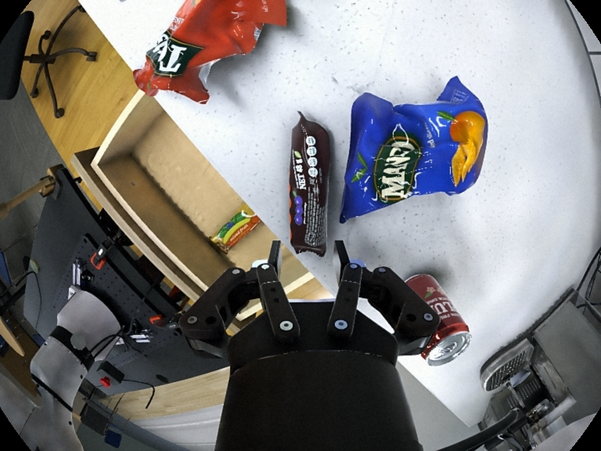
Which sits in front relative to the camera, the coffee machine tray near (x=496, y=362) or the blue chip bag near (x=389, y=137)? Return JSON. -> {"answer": "blue chip bag"}
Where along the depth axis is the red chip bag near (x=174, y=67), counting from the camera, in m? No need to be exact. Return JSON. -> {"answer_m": 0.12}
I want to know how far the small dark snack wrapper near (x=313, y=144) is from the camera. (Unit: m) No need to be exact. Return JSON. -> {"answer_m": 0.18}
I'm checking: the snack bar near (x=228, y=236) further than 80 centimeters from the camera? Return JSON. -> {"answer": false}
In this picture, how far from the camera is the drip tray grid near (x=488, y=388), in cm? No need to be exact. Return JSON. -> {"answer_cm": 39}
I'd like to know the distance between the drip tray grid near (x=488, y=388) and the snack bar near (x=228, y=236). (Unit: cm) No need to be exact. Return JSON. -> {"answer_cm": 73}
